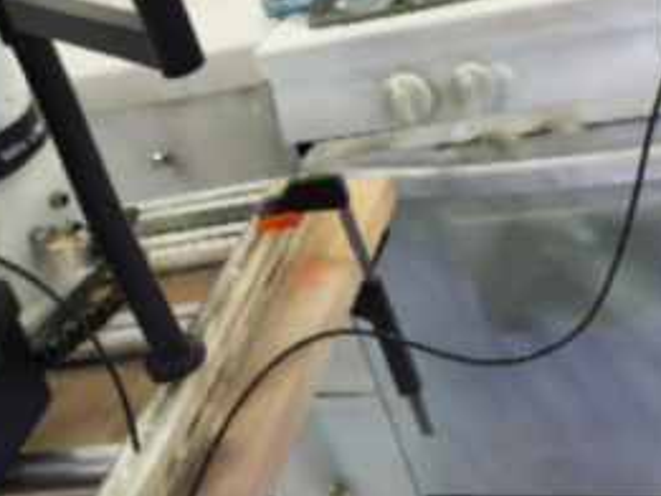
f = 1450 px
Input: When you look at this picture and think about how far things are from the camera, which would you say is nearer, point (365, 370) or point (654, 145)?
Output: Point (654, 145)
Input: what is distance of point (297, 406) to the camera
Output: 1.09 m
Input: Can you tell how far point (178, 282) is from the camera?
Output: 1.27 m
